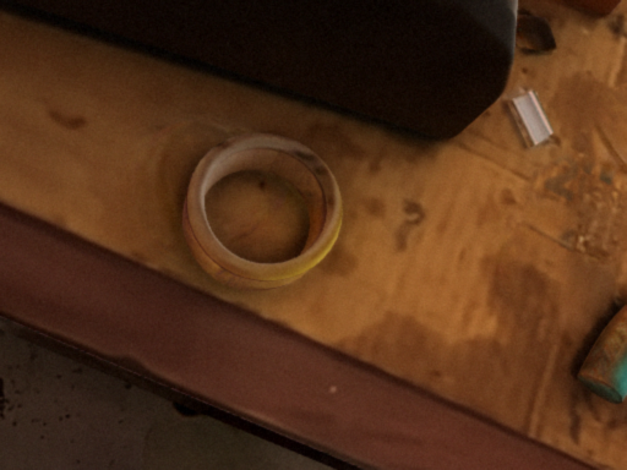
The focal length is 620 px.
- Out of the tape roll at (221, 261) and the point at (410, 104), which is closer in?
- The tape roll at (221, 261)
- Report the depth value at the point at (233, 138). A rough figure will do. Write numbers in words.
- Eighteen centimetres
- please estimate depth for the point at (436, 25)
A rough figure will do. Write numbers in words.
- Sixteen centimetres
